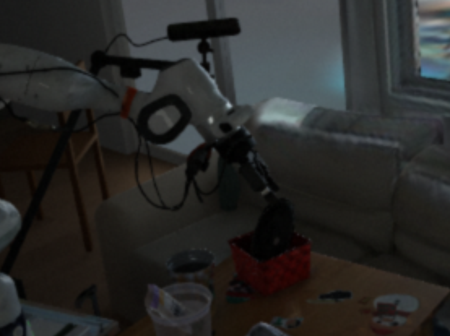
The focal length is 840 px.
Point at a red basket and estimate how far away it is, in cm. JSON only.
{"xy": [285, 270], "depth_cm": 173.4}
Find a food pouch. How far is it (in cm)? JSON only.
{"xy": [260, 333], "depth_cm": 156.6}
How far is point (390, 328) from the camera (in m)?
1.593
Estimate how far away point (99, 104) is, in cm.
175.1
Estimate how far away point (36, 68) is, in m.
1.623
